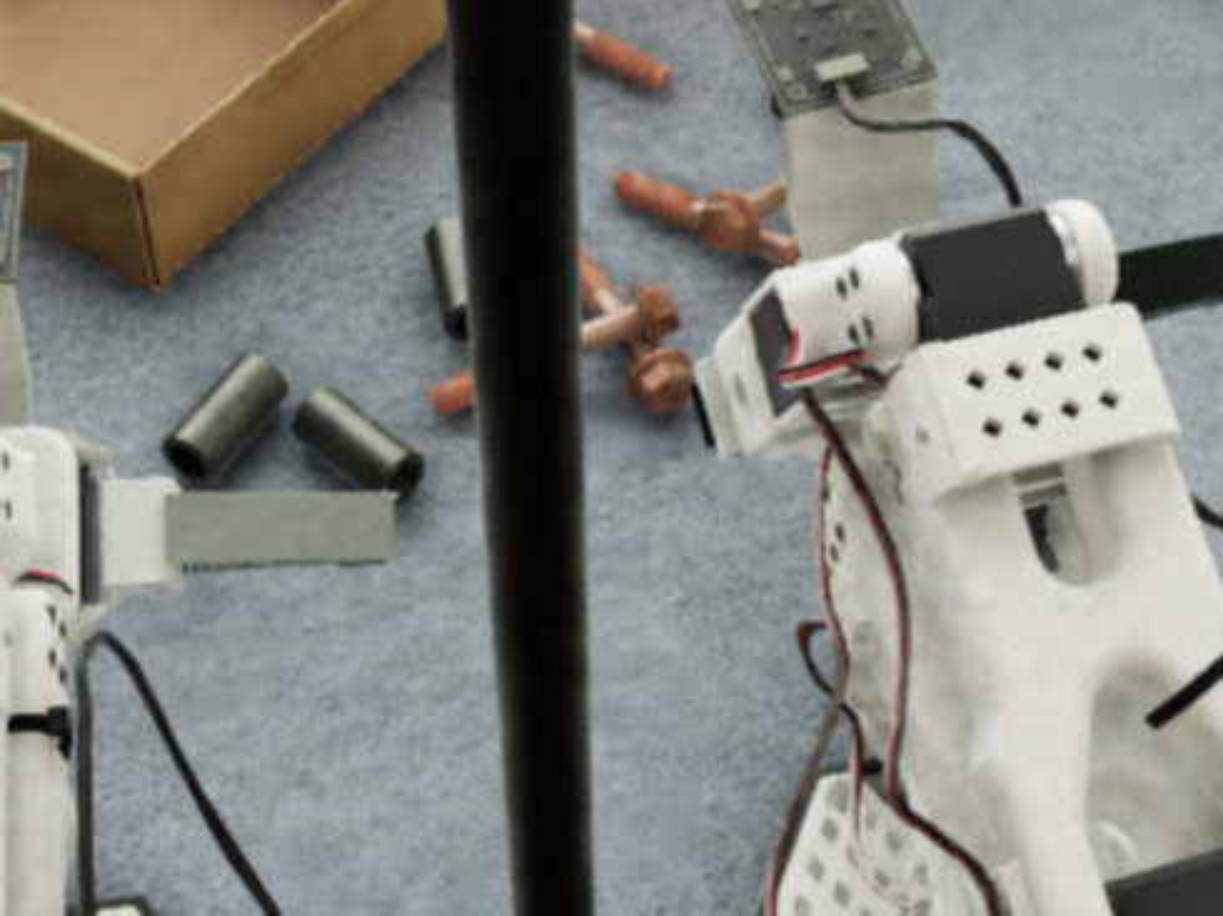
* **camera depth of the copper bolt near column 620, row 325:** 68.8 cm
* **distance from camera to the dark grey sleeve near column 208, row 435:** 65.8 cm
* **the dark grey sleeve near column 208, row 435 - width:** 1.8 cm
